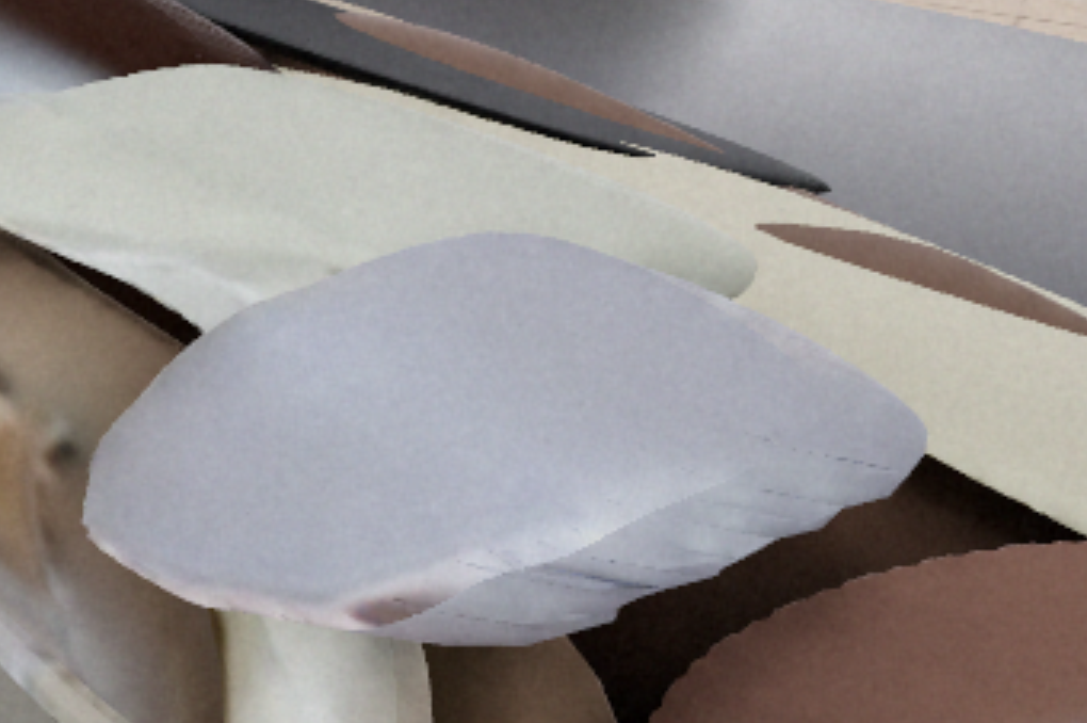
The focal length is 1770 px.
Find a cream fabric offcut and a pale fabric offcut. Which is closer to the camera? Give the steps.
Cream fabric offcut: at (311, 206), depth: about 15.8 cm
Pale fabric offcut: at (426, 503), depth: about 11.4 cm
Depths: 11.4 < 15.8
Closer to the camera: pale fabric offcut
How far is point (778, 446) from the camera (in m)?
0.120
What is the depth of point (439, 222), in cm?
15.3
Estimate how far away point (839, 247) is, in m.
0.227
